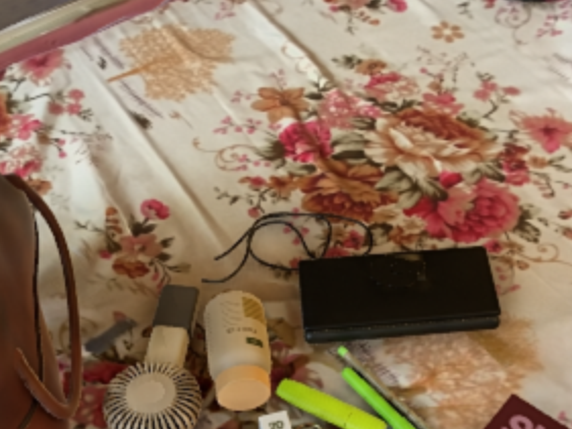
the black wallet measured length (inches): 7.5
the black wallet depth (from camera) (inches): 38.4
